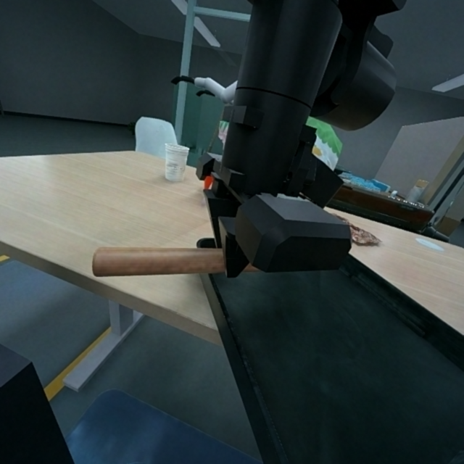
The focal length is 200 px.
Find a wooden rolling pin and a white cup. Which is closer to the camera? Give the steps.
Wooden rolling pin: pixel (154, 262), depth ≈ 17.1 cm
White cup: pixel (172, 154), depth ≈ 58.9 cm
Depths: 17.1 < 58.9
Closer: wooden rolling pin
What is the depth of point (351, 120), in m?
0.174
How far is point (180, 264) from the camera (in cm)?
17.9
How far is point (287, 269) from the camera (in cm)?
10.3
